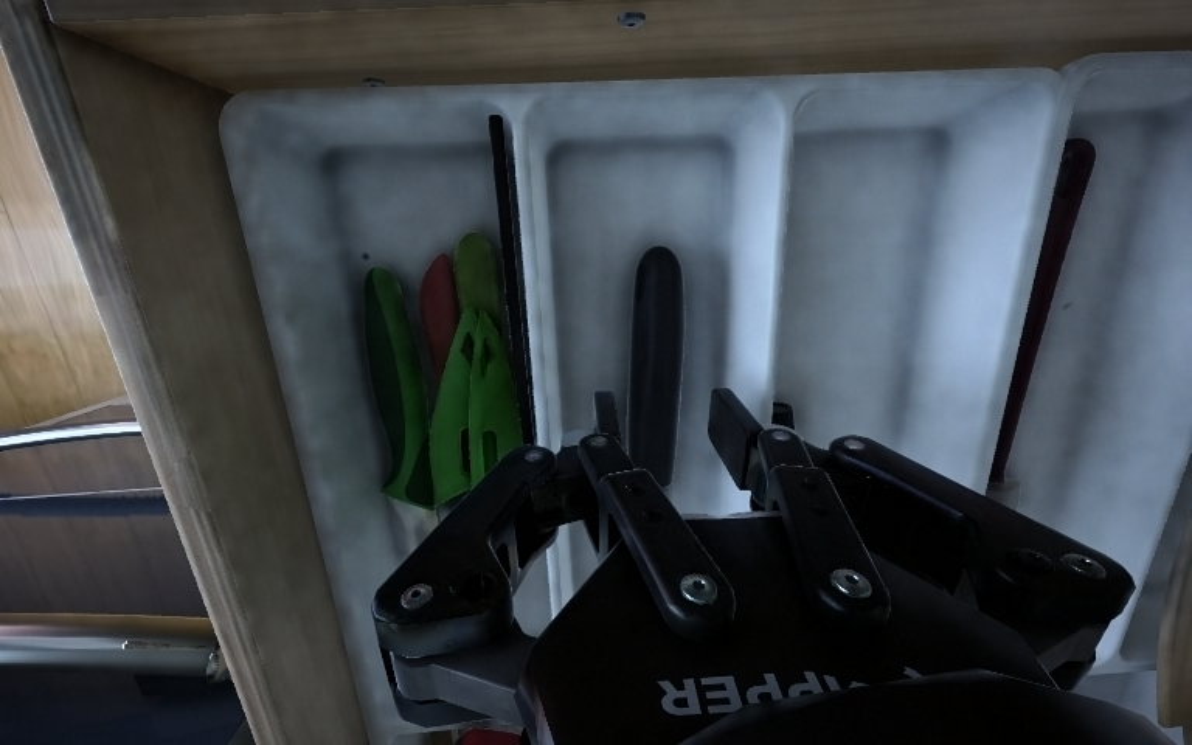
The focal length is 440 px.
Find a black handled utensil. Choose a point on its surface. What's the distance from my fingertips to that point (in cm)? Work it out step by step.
Where the fingertips would meet: at (660, 412), depth ≈ 17.3 cm
Black handled utensil: at (658, 342), depth ≈ 18.6 cm
Forward = object depth - fingertip depth = 18.6 - 17.3 = 1.3 cm
Right of the fingertips ≈ 0.2 cm
Down from the fingertips ≈ -2.8 cm
Distance = sqrt(forward^2 + right^2 + down^2) = sqrt(1.3^2 + 0.2^2 + (-2.8)^2) = 3.1 cm
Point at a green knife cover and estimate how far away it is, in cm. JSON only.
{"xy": [453, 419], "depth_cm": 20.8}
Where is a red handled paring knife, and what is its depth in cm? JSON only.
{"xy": [443, 329], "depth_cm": 19.8}
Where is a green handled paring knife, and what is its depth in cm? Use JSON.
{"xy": [485, 292], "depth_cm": 19.5}
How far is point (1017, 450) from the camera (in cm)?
23.5
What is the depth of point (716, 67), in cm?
15.4
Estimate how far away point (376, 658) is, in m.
0.212
